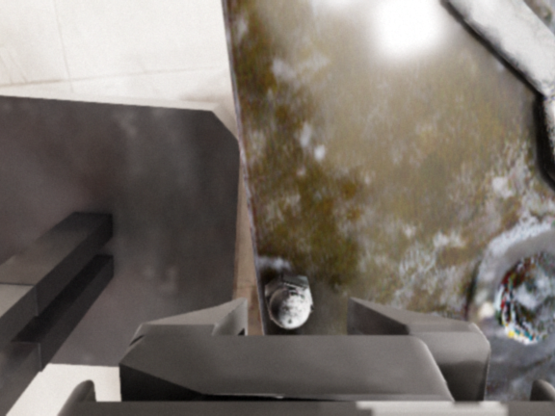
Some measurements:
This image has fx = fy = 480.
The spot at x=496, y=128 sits 19 centimeters from the camera.
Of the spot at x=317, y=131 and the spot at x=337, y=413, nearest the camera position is the spot at x=337, y=413.
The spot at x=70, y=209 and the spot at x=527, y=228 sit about 98 centimeters from each other.
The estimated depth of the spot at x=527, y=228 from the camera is 20 centimeters.
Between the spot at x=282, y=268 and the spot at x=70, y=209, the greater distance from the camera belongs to the spot at x=70, y=209.
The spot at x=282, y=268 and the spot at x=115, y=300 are 97 centimeters apart.
